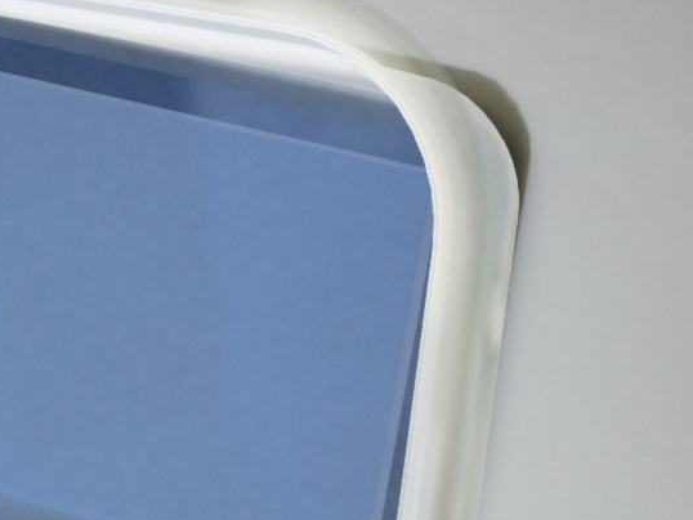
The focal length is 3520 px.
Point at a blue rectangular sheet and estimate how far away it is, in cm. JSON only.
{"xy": [39, 300], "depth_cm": 43.4}
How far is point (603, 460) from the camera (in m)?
0.415
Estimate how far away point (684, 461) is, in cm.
41.1
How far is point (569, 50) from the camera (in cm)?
41.1
